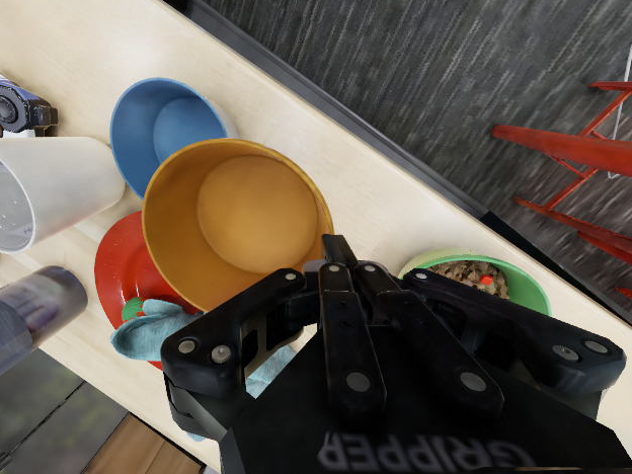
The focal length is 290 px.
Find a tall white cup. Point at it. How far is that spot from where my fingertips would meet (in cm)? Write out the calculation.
Where the fingertips would meet: pixel (331, 249), depth ≈ 16.5 cm
Tall white cup: pixel (51, 188), depth ≈ 24.9 cm
Ahead = object depth − fingertip depth = 24.9 − 16.5 = 8.4 cm
Right of the fingertips ≈ -22.0 cm
Down from the fingertips ≈ -4.6 cm
Total distance = √(ahead² + right² + down²) = √(8.4² + (-22.0)² + (-4.6)²) = 24.0 cm
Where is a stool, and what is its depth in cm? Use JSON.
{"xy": [558, 147], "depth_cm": 70.9}
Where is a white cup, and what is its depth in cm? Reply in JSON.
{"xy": [2, 205], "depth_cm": 28.7}
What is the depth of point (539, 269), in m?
0.266
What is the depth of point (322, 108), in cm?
116.2
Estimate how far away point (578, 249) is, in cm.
109.8
